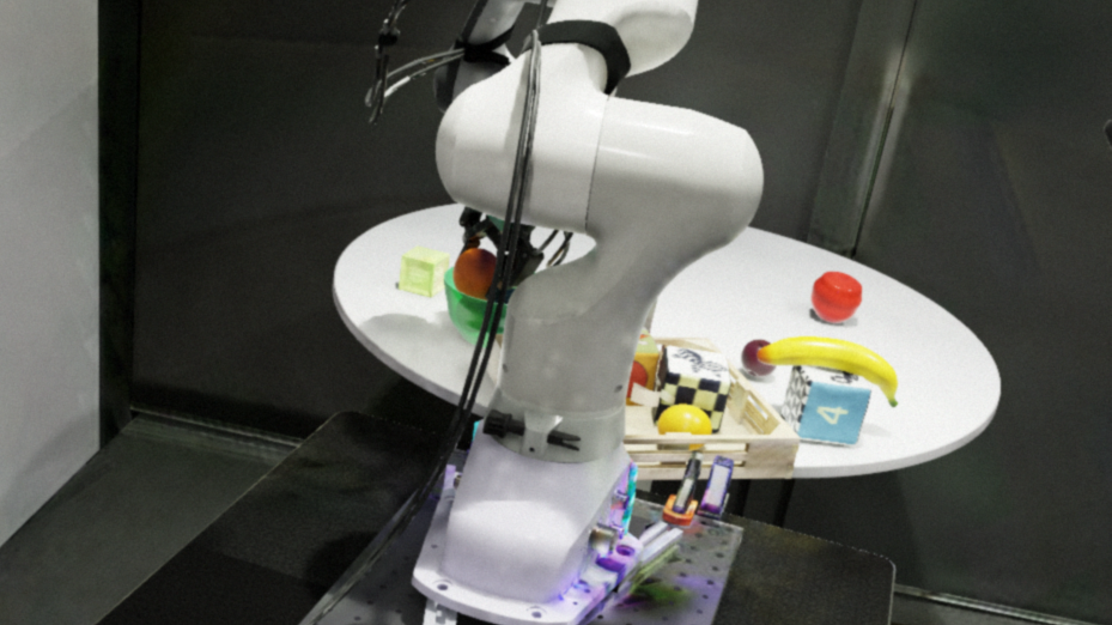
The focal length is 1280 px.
Which of the block at (834, 395) and the red toy fruit at (826, 301) is at the greater distance from the camera? the red toy fruit
Can the hand, opened 0.2 meters, get around the red toy fruit at (826, 301)? yes
How far would I have to move to get from the toy banana at (806, 350) to the light green block at (430, 275) in a straight line? 0.56 meters
What's the range from the camera to the light green block at (430, 275)? 1.86 meters
